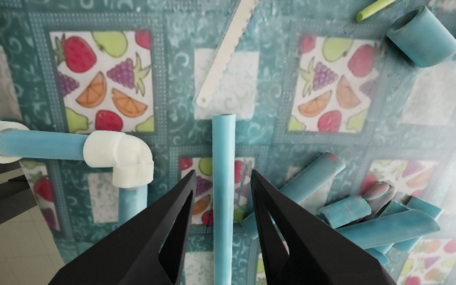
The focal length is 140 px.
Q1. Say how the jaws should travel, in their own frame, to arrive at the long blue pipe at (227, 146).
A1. 0.4 cm to the right, 1.6 cm up, 1.8 cm forward

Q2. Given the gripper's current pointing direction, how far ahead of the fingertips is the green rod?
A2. 6.5 cm

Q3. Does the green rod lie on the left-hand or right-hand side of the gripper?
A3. Right

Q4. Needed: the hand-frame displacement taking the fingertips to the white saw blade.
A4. 0.3 cm to the right, 8.5 cm up, 6.0 cm forward

